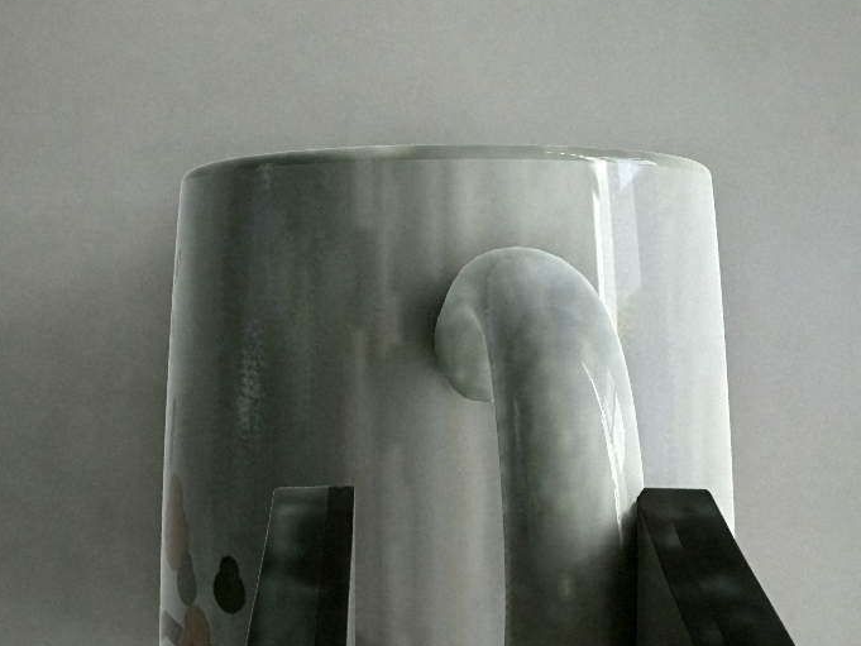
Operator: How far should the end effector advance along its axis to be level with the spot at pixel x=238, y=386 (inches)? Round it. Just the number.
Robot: 2
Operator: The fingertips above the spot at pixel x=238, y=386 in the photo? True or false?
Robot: false
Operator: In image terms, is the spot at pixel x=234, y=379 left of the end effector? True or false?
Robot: true
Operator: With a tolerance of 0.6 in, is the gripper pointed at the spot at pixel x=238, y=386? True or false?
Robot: false
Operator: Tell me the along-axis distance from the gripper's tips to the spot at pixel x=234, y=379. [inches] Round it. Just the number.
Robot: 2
